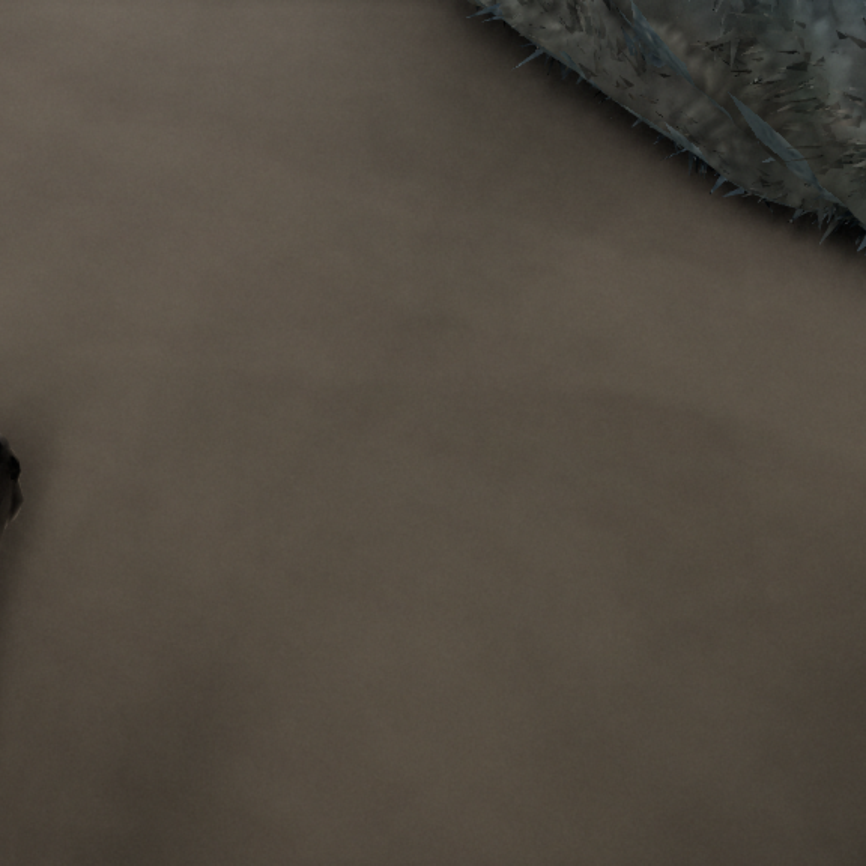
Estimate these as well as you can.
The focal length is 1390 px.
The distance from the fingertips to the surface at (623, 254) is 0.036 m.
The gap between the jaw tips and the surface at (379, 397) is about 0.022 m.
